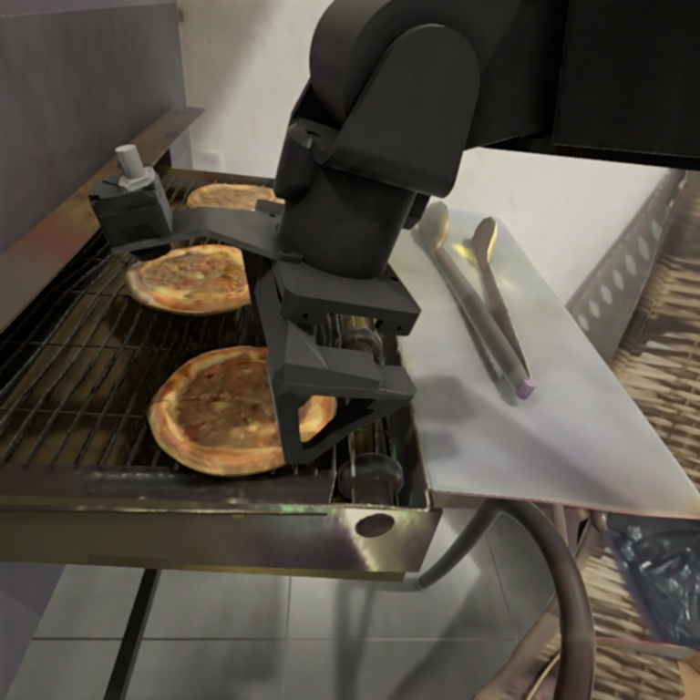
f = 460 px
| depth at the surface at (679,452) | 756 mm. |
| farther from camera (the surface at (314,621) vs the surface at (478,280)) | The surface at (314,621). |
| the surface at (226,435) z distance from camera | 257 mm. |
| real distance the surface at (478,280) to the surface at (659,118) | 319 mm. |
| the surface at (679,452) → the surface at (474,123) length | 801 mm. |
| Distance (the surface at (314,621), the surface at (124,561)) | 862 mm. |
